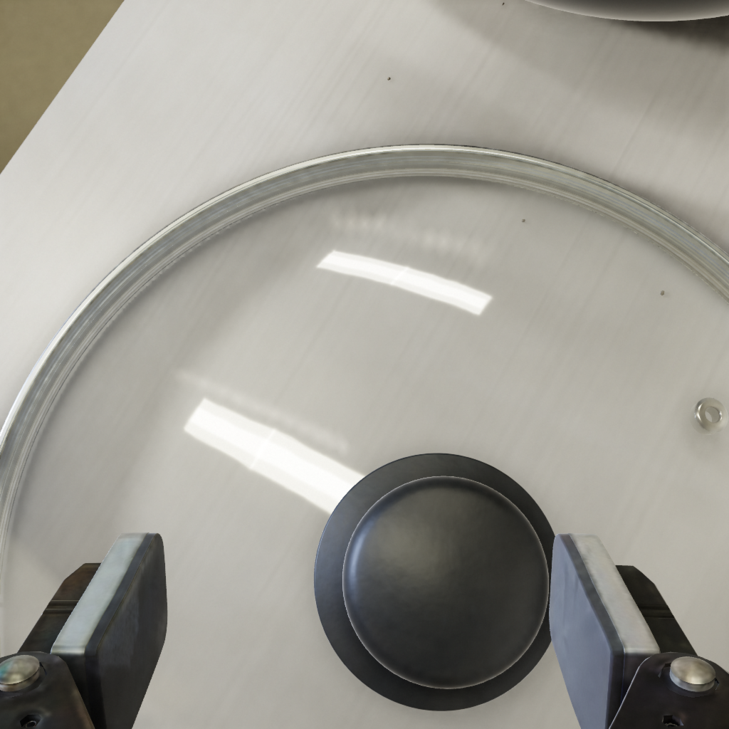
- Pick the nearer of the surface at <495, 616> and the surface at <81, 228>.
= surface at <495, 616>
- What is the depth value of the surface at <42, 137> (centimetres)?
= 27.2
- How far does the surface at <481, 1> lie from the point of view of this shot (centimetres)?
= 28.1
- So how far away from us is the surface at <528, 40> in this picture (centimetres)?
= 27.7
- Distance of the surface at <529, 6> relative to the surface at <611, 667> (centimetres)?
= 22.6
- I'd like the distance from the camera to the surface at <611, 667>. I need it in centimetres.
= 11.7
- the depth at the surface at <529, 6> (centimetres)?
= 28.0
